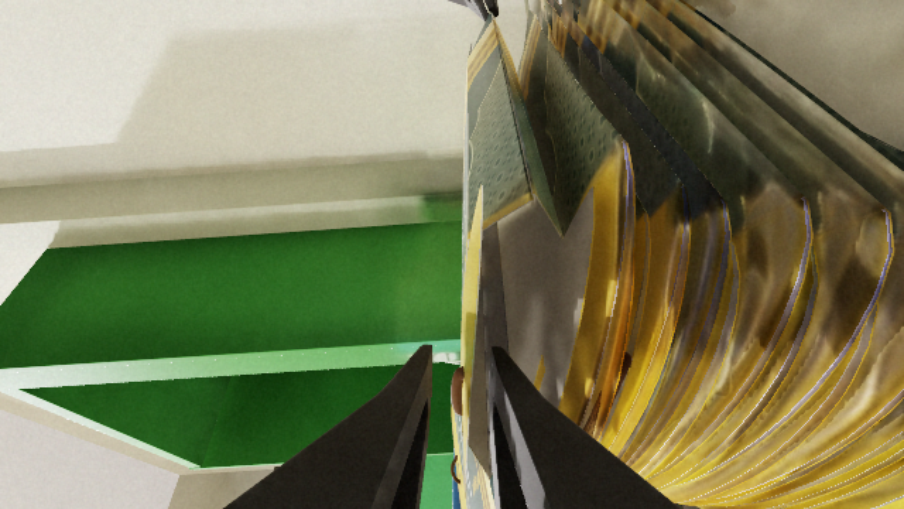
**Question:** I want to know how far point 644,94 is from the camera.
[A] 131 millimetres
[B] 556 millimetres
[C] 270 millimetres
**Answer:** A

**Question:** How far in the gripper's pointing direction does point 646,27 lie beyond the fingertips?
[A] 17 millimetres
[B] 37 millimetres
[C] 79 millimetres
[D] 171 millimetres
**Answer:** C

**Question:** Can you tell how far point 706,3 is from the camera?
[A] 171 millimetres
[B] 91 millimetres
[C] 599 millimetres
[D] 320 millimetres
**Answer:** A

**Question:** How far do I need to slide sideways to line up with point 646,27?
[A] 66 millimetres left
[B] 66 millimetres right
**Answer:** B

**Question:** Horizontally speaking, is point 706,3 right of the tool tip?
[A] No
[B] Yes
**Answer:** B

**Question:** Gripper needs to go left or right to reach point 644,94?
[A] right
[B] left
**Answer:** A

